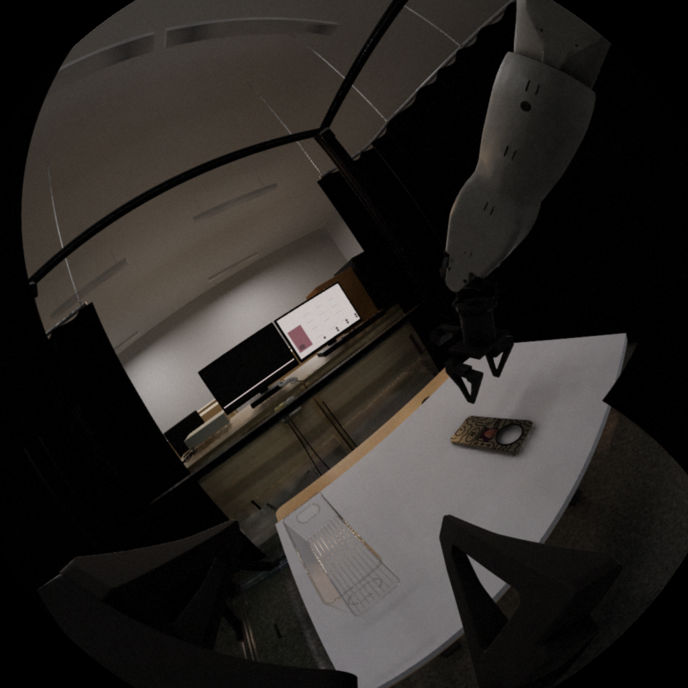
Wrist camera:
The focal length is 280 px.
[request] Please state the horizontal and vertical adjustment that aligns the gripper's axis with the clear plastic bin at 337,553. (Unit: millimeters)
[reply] Left by 10 millimeters and down by 306 millimeters
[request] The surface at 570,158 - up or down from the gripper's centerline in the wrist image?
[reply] Up
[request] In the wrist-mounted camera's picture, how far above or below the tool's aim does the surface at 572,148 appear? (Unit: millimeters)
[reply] Up by 264 millimeters
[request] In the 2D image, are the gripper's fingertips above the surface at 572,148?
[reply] No
